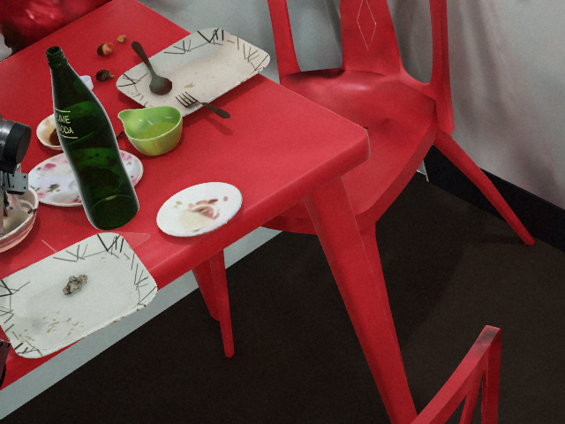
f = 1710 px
Query: Is the camera more than 560 cm away from the white square plate at x=102, y=258?
Result: No.
Query: Give me the range from the camera to the spot at x=282, y=2. Give it in centimeters.
Result: The camera is 319 cm from the spot at x=282, y=2.
Query: Is the spot at x=401, y=147 nearer to the camera than the red chair at x=464, y=378, or the other way round?
Result: The nearer one is the red chair at x=464, y=378.
Query: Find the depth of the small white saucer at x=210, y=204. Give it in centimeters.
Result: The depth is 246 cm.
Query: Estimate depth: the spot at x=173, y=230. Give it in centimeters.
Result: It's about 242 cm away.
Query: Which object has the greater depth, the spot at x=228, y=34 or the green soda bottle at x=82, y=130?
Result: The spot at x=228, y=34 is more distant.
